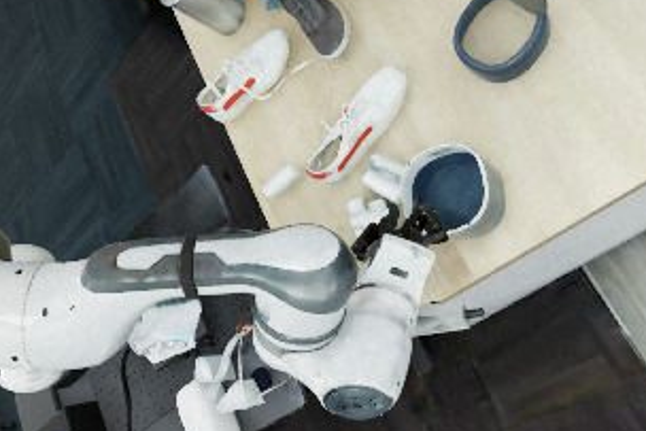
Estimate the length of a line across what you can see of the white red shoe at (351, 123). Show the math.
Actual size ≈ 23.8 cm
Opposite edges: (310, 175), (397, 68)
Size in the image = sqrt((397 - 310)^2 + (175 - 68)^2) = 138 px
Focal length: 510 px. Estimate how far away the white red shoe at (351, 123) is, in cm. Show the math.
Distance = focal length * actual size / size in the image = 510 * 23.8 / 138 = 88.0 cm
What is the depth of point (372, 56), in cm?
94.7
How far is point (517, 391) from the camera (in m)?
1.618
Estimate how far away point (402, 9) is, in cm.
91.7
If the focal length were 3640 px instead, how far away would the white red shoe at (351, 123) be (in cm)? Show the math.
Distance = focal length * actual size / size in the image = 3640 * 23.8 / 138 = 627.8 cm
